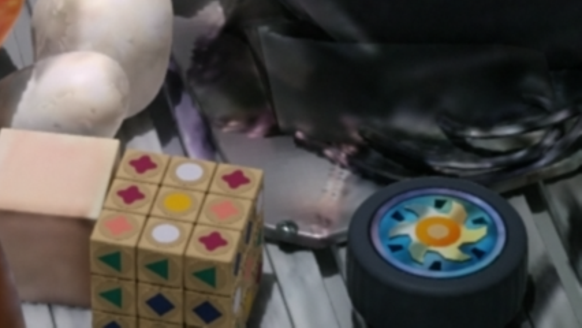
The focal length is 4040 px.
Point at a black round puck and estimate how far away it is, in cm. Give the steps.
Location: (436, 275)
Opposite edges: (345, 252), (528, 252)
Apparent size = 528 - 345 = 183 px
Physical size: about 6.9 cm
Depth = focal length * physical size / apparent size = 4040 * 6.9 / 183 = 152.3 cm
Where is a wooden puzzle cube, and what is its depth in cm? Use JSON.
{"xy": [186, 233], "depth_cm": 150.6}
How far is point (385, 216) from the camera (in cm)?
155.0
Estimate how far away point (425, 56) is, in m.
1.635
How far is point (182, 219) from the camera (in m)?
1.512
